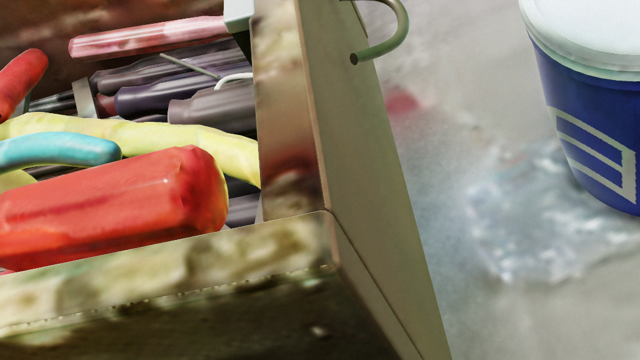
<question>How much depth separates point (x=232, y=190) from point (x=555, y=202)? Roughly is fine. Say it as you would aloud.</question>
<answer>Fifty-six centimetres.</answer>
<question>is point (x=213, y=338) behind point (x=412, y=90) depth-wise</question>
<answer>No.</answer>
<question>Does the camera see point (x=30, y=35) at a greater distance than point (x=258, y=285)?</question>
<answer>Yes.</answer>
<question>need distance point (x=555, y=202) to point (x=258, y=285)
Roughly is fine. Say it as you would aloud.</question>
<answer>Seventy-six centimetres.</answer>
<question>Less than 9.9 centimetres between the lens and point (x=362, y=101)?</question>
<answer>No.</answer>
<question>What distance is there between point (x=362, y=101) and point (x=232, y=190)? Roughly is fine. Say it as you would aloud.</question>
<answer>Six centimetres.</answer>
